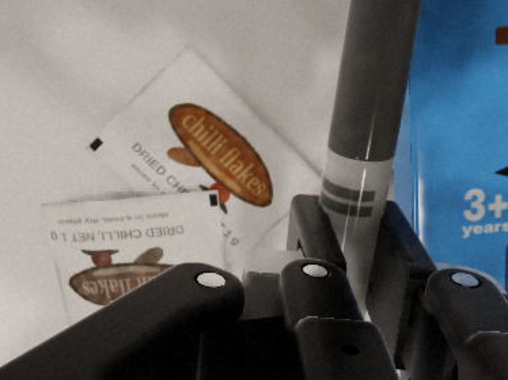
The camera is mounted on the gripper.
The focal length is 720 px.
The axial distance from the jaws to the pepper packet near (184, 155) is 6.0 cm.
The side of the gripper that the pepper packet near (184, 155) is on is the left.
